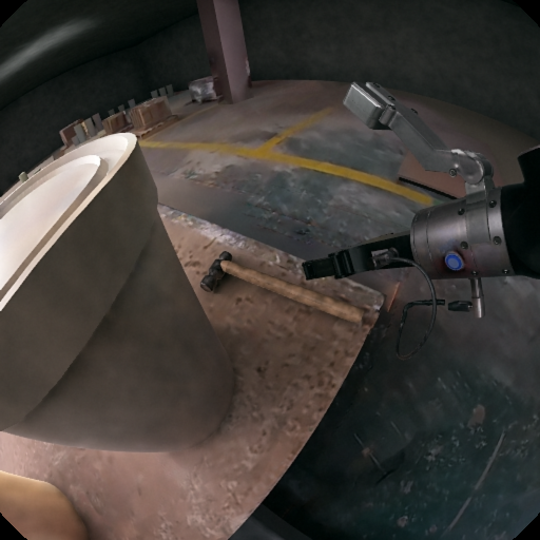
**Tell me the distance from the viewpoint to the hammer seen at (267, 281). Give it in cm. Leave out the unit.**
45

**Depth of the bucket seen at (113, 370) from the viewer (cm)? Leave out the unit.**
12

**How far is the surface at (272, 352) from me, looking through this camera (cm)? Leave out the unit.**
39

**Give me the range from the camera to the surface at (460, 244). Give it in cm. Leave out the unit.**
12

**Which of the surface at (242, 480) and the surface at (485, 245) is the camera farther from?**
surface at (242, 480)

